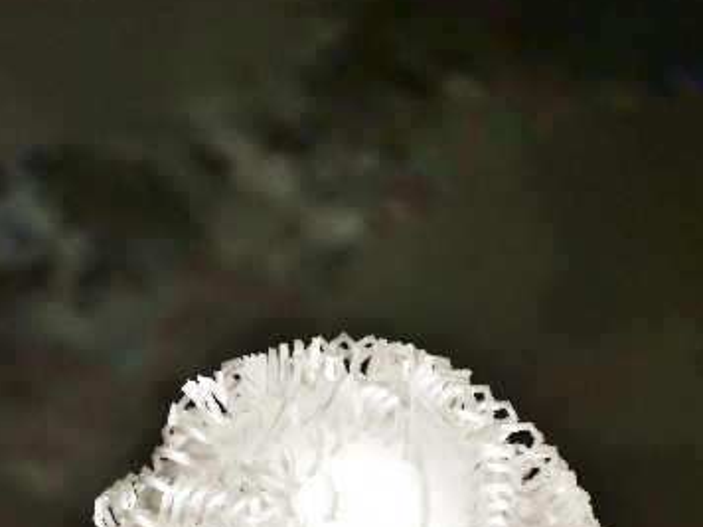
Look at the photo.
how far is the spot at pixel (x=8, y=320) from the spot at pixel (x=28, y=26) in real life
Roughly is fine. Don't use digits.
Four centimetres.

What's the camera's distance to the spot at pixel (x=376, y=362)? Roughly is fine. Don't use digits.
Thirteen centimetres.

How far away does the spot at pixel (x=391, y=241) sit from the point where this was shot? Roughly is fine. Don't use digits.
Fifteen centimetres.

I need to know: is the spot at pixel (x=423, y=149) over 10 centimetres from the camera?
Yes.

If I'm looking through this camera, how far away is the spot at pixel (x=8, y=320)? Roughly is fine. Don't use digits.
Fifteen centimetres.

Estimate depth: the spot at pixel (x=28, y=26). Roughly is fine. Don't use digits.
Sixteen centimetres.

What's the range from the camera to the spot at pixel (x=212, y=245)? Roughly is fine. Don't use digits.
Fifteen centimetres.

